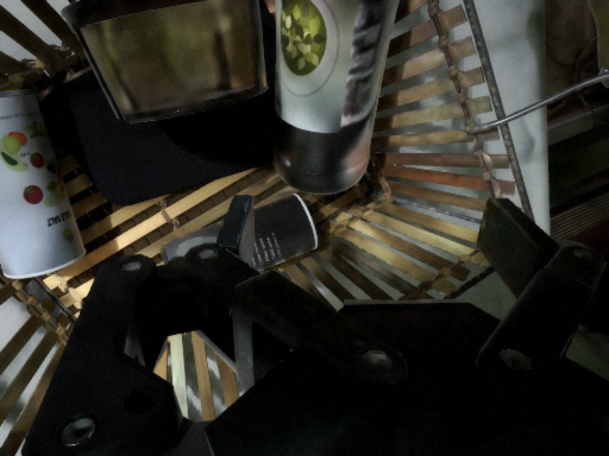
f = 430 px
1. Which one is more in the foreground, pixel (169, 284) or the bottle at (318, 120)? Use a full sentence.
Between pixel (169, 284) and the bottle at (318, 120), the lens is nearest to pixel (169, 284).
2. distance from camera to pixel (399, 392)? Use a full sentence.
The range from the camera to pixel (399, 392) is 7.4 cm.
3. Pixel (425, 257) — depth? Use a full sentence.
Looking through the camera, pixel (425, 257) is about 27.6 cm away.
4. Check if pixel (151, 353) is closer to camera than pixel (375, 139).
yes
